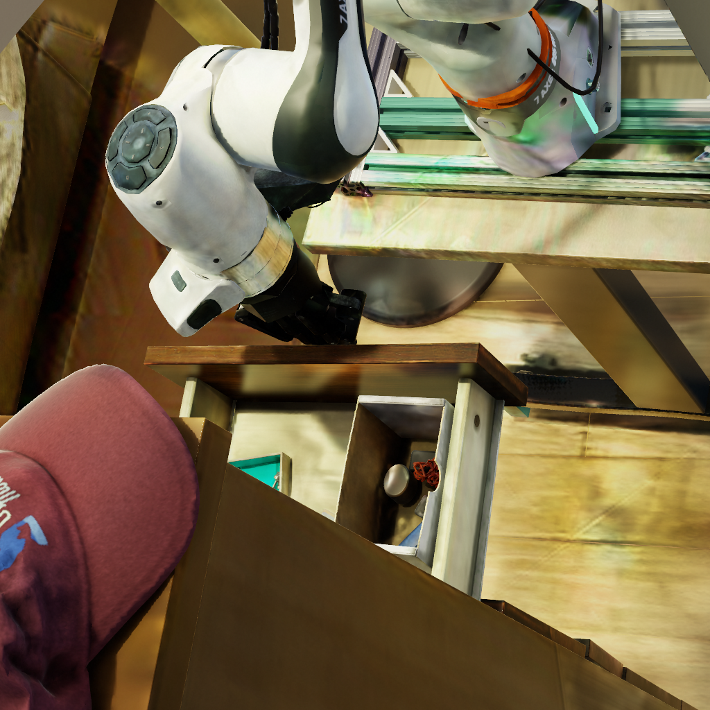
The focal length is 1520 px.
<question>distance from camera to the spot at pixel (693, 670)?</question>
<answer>Roughly 2.22 meters.</answer>
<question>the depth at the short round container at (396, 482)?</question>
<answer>The depth is 1.39 meters.</answer>
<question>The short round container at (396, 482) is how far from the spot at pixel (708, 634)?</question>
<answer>The distance is about 1.01 meters.</answer>
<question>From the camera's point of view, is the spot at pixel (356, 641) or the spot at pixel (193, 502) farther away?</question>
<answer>Farther: the spot at pixel (356, 641)</answer>
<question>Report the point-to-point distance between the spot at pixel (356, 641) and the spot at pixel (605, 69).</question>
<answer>About 0.86 meters apart.</answer>
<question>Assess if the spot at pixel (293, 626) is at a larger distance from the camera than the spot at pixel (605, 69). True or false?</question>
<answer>false</answer>
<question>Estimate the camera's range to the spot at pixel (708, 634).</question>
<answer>Close to 2.23 meters.</answer>
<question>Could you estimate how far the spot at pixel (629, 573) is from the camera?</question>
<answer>2.31 meters.</answer>
